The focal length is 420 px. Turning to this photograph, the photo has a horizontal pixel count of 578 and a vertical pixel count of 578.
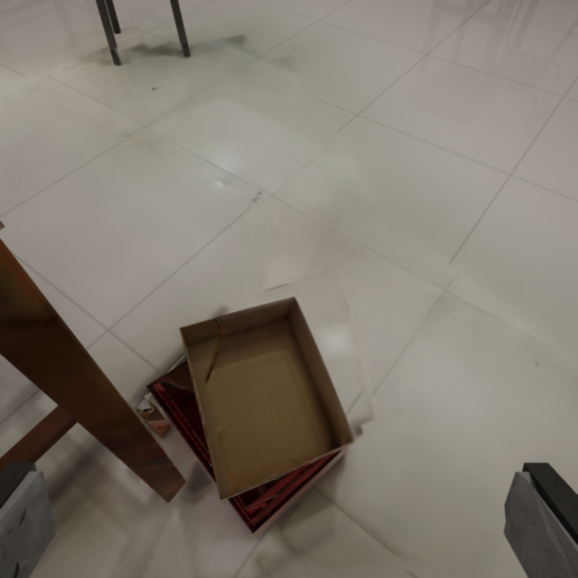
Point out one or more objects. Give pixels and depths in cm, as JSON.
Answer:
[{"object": "small box", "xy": [159, 421], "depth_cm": 87.1}, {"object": "empty cardboard box", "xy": [254, 431], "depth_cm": 80.8}]

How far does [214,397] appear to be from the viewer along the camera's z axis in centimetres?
83.2

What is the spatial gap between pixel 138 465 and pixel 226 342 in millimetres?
314

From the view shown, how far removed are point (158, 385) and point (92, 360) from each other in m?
0.45

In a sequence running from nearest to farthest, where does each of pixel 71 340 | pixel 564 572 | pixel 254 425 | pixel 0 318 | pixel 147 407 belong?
pixel 564 572
pixel 0 318
pixel 71 340
pixel 254 425
pixel 147 407

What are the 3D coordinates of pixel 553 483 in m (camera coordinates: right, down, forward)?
(0.046, 0.034, 0.073)

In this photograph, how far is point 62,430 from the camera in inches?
31.06

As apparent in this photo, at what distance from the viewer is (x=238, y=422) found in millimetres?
812

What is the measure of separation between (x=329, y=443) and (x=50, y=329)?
595 millimetres

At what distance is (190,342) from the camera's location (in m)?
0.88

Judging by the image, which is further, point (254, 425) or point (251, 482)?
point (254, 425)

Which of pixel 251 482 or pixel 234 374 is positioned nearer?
pixel 251 482

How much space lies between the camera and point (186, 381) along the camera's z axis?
0.91 metres

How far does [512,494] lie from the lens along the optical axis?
7.6cm

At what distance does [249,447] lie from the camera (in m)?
0.79

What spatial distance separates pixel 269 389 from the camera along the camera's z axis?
857 mm

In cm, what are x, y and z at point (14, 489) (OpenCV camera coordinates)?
(-4.7, 3.4, 7.2)

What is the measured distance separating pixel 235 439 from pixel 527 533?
77.5cm
